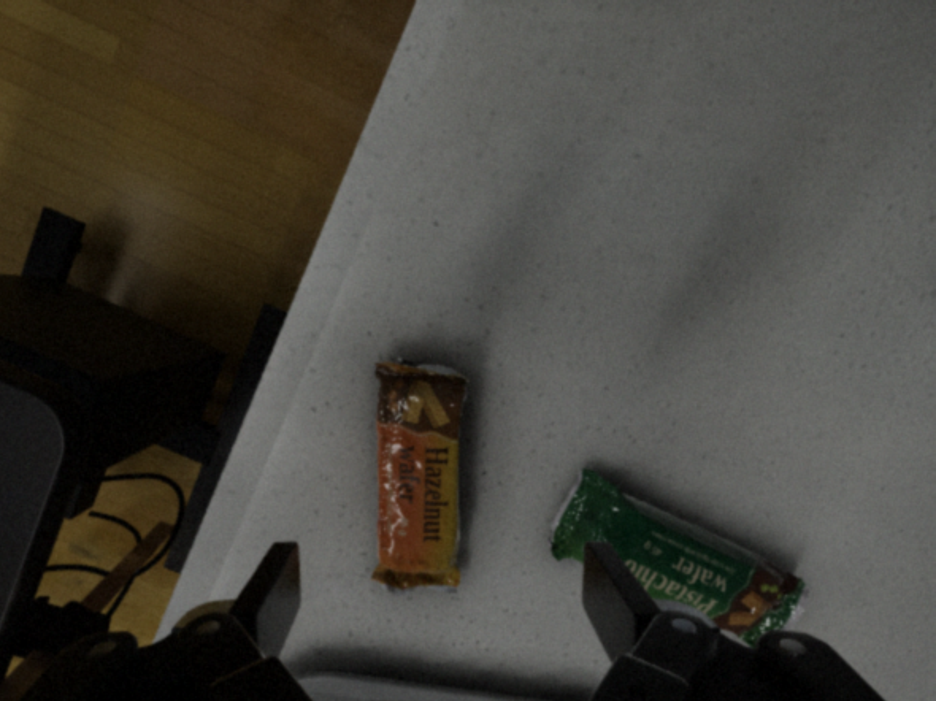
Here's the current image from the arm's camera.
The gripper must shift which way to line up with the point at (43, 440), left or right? Left
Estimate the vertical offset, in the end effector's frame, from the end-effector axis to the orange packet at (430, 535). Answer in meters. 0.034 meters down
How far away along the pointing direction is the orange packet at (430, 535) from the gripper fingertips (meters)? Around 0.079 meters
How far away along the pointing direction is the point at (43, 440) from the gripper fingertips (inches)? Around 5.4 inches
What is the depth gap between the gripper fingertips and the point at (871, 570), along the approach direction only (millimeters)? Around 107 millimeters
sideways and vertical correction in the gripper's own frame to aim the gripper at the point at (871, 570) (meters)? 0.247 meters to the right, then 0.069 meters down
